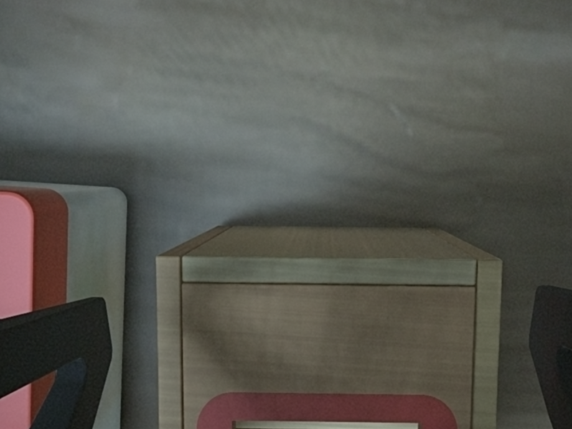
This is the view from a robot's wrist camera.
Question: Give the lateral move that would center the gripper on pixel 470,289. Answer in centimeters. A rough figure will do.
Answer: Roughly 4 centimeters right for pixel 470,289.

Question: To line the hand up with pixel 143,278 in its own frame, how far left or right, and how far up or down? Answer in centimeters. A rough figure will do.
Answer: Shift 7 centimeters left and 4 centimeters down.

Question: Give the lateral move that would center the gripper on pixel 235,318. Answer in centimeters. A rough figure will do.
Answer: Roughly 2 centimeters left for pixel 235,318.

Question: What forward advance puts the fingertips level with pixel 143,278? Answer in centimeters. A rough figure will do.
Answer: Estimated 10 centimeters.

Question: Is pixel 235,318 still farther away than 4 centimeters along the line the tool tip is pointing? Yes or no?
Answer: No

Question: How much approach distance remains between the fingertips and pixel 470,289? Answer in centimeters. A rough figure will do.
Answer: About 2 centimeters along the axis.

